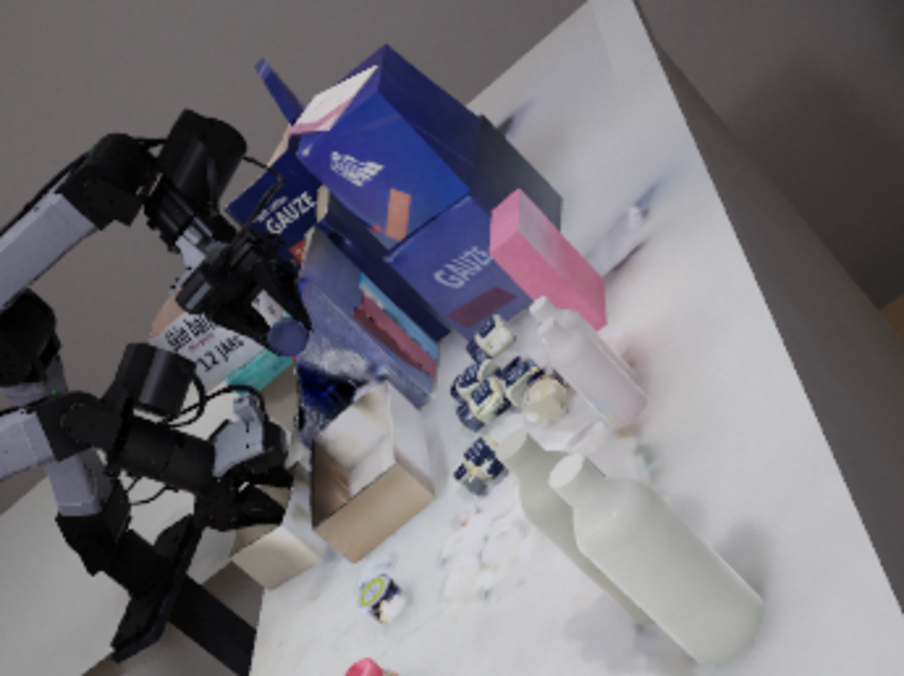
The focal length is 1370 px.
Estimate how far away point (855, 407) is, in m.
1.354
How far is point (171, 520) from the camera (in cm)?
207.7
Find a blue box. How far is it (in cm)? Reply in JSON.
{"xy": [431, 347], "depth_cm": 156.2}
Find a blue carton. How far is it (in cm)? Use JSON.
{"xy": [383, 166], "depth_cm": 139.4}
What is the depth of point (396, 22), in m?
2.901
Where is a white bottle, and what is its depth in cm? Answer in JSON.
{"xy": [645, 572], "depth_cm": 85.0}
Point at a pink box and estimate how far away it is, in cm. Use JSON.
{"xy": [569, 279], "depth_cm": 131.1}
